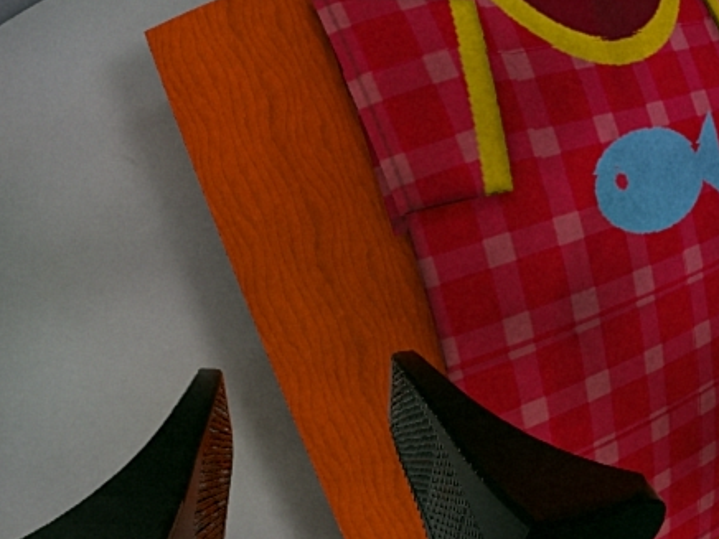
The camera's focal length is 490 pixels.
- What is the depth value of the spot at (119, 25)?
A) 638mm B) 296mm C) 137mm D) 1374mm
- B
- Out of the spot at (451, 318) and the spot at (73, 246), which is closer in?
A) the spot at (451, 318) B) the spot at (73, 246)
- A
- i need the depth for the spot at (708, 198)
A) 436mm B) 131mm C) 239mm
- C
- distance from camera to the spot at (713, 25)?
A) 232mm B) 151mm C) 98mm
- A
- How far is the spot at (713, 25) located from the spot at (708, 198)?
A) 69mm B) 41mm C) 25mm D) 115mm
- D
